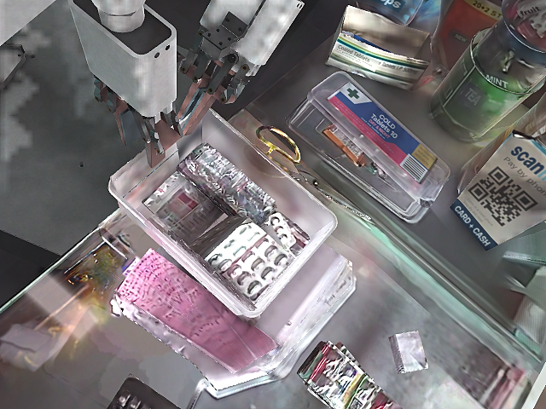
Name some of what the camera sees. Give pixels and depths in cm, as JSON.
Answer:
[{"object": "large translucent plastic box", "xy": [319, 222], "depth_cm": 63.9}, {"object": "qr code sign", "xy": [502, 198], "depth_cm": 66.8}, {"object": "small box", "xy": [402, 348], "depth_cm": 63.4}, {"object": "labelled case", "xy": [377, 127], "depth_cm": 75.5}, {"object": "medicine strips", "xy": [199, 210], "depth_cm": 66.1}, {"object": "jar", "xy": [473, 104], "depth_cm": 73.7}]

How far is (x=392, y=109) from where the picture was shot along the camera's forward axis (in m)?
0.809

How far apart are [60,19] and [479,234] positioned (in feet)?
3.311

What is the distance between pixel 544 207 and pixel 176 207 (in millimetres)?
458

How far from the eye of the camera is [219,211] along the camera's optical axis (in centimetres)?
66.6

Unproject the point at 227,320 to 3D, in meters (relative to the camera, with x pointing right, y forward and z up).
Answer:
(-0.055, 0.619, -0.140)

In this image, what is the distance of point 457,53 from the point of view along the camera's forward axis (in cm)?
82.5

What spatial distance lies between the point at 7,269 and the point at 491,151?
1.181 metres

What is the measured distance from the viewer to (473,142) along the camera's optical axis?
81.3cm

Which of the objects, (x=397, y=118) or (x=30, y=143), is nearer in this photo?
(x=397, y=118)

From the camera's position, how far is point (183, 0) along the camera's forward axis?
1.765 m

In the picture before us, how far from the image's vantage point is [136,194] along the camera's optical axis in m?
0.628

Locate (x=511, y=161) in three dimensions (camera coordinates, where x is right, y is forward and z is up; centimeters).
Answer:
(29.1, 62.6, 5.3)

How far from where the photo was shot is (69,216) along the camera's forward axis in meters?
0.997

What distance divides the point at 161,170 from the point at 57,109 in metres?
0.563

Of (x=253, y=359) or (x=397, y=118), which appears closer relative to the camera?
(x=253, y=359)

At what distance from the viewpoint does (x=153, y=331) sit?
60.0cm

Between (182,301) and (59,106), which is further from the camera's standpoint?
(59,106)
